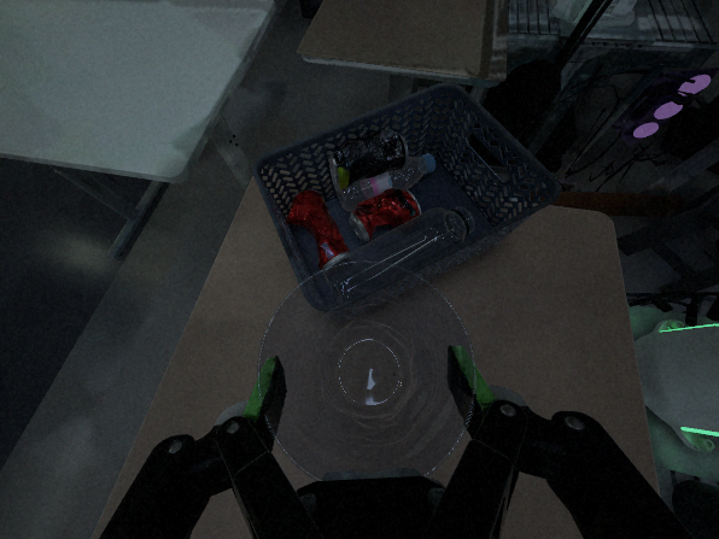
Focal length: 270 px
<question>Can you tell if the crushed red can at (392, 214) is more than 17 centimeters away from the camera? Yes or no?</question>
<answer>yes</answer>
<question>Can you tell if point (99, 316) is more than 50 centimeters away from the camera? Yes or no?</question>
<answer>yes</answer>
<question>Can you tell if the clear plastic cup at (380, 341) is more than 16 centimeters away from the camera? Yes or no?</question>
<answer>yes</answer>
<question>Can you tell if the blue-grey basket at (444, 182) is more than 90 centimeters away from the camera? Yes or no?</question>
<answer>no</answer>
